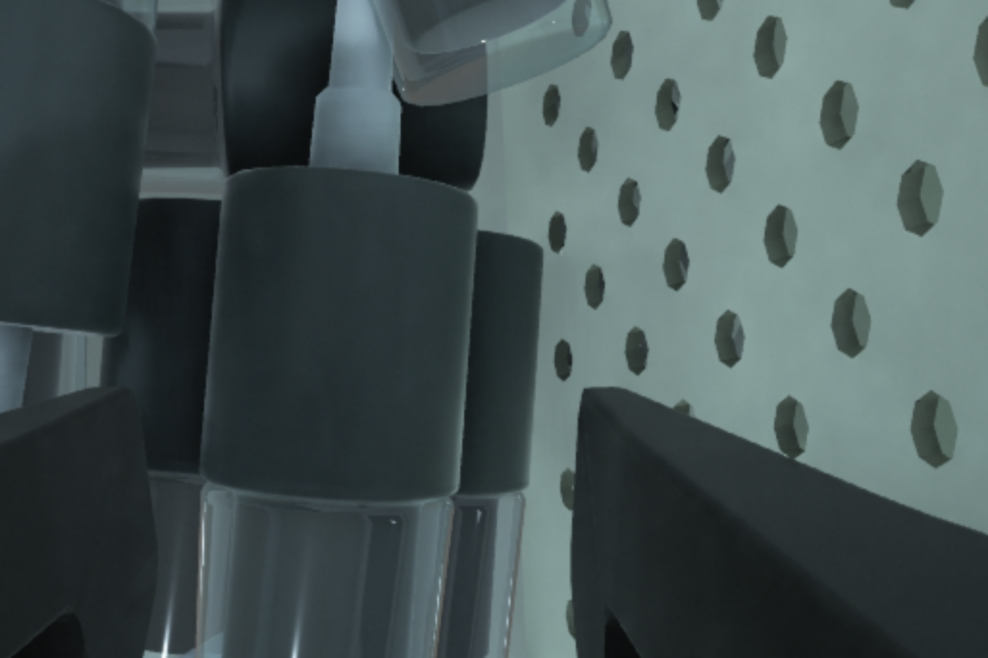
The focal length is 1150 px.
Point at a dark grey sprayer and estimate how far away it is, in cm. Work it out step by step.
Pixel: (384, 431)
Edge pixels: (212, 314), (469, 332)
Span in the image = √((469 − 212)² + (332 − 314)²) = 258 px
Physical span ≈ 1.9 cm
Distance = focal length × physical span / span in the image = 1150 × 1.9 / 258 = 8.5 cm
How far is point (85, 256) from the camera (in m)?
0.079
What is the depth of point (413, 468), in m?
0.082
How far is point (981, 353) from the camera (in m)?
0.067
